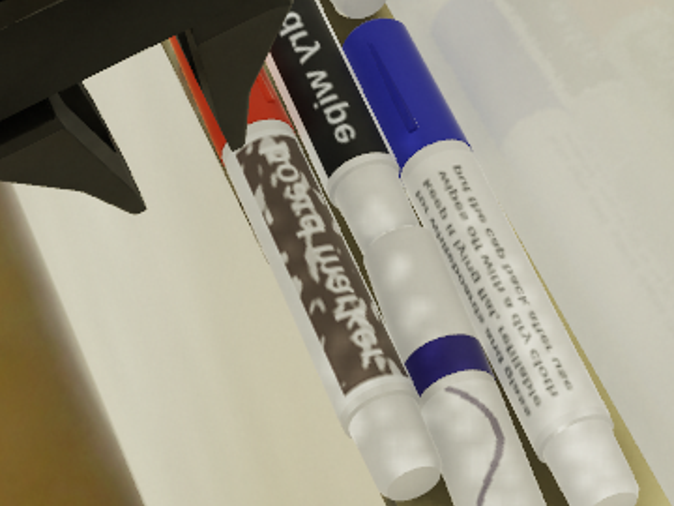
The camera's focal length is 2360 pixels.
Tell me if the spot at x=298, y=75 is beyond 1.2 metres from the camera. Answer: no
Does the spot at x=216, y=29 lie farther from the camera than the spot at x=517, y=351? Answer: no
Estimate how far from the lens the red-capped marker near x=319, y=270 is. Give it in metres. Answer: 0.51
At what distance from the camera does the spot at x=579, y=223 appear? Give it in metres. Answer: 0.50
